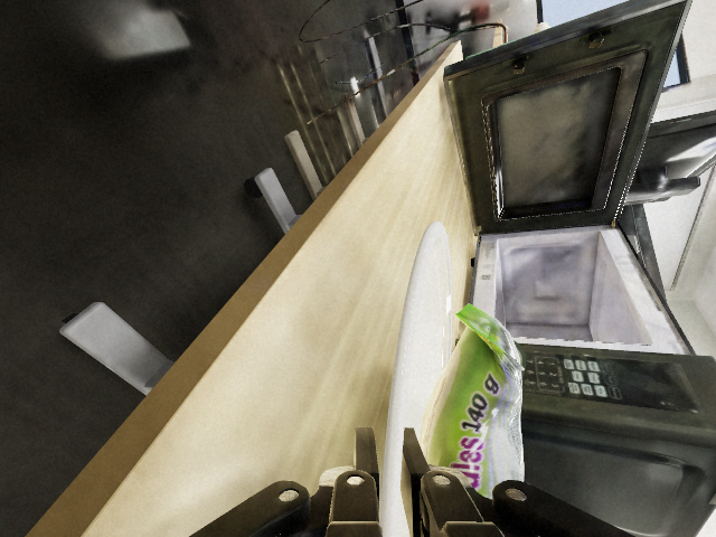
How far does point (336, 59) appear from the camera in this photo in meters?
1.507

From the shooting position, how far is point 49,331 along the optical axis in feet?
1.792

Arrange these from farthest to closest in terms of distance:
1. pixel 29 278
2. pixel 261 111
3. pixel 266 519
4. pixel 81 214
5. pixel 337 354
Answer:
pixel 261 111, pixel 81 214, pixel 29 278, pixel 337 354, pixel 266 519

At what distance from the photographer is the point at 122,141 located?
2.165 feet

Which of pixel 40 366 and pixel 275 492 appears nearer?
pixel 275 492

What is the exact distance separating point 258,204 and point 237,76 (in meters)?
0.398

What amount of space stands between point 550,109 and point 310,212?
1.513ft

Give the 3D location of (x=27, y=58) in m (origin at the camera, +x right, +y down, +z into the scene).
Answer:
(-0.587, -0.372, 0.533)

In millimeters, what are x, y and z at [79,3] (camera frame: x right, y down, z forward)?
(-558, -531, 602)

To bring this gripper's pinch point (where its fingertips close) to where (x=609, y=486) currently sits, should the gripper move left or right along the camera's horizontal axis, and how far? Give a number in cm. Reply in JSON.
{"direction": "right", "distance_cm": 27.2}

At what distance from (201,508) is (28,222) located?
70.6 cm

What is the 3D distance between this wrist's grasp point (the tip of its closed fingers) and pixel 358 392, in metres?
0.051

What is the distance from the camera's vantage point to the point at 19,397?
1.674 feet

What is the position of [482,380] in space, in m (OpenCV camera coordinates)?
(0.062, 0.056, 0.149)

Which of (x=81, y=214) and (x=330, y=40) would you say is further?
(x=330, y=40)

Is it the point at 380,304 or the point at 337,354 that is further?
the point at 380,304

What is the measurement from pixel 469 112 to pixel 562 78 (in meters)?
0.115

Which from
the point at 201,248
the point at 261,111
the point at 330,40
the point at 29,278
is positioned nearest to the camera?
the point at 29,278

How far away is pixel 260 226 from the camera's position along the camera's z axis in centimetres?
101.2

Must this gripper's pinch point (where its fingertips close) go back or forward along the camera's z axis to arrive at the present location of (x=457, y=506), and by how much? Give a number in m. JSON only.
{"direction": "back", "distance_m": 0.054}

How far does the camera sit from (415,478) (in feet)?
0.305

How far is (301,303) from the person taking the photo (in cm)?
13.5

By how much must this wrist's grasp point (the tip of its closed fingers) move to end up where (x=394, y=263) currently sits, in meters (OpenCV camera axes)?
(0.018, -0.083, 0.112)

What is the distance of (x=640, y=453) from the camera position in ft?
0.967

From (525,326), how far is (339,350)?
711 mm

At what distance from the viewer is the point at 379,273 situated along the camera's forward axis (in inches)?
8.42

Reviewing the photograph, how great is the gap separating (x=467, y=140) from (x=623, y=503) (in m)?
0.516
